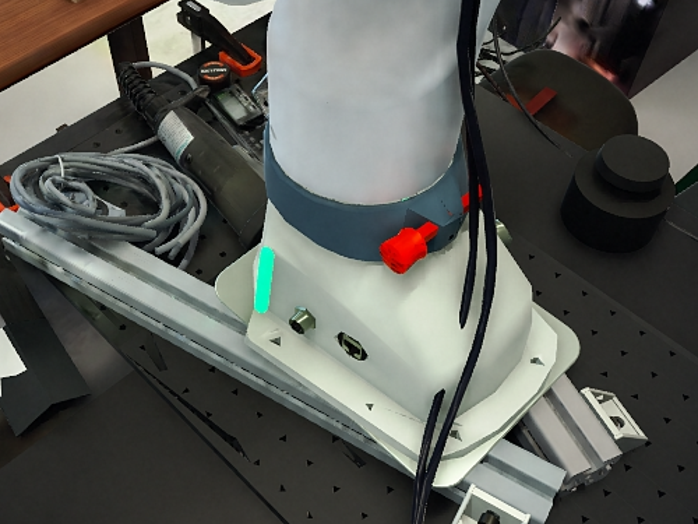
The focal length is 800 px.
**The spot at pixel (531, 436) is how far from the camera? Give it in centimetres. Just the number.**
54.9

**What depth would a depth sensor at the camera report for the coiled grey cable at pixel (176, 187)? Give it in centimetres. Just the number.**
65.8

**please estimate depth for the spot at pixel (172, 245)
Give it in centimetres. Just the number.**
61.1

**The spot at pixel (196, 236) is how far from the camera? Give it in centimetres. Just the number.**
65.5

